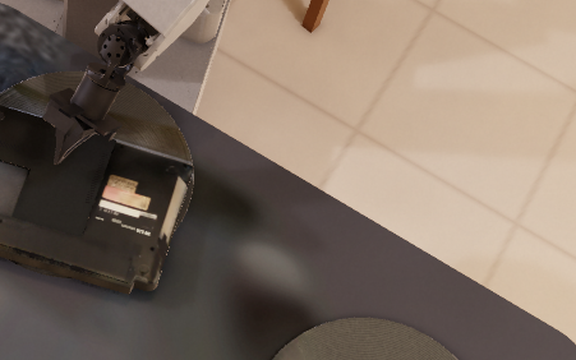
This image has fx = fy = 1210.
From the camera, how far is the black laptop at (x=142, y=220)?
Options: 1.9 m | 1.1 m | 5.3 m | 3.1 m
1.9 m
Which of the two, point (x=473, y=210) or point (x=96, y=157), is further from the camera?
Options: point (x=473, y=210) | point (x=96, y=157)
point (x=473, y=210)
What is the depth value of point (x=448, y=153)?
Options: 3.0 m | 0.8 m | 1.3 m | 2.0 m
3.0 m
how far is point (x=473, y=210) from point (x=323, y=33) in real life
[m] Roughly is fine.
0.6 m
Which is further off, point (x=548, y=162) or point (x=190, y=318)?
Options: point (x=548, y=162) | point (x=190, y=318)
point (x=548, y=162)
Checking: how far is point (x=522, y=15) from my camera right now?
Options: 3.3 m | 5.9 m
3.3 m
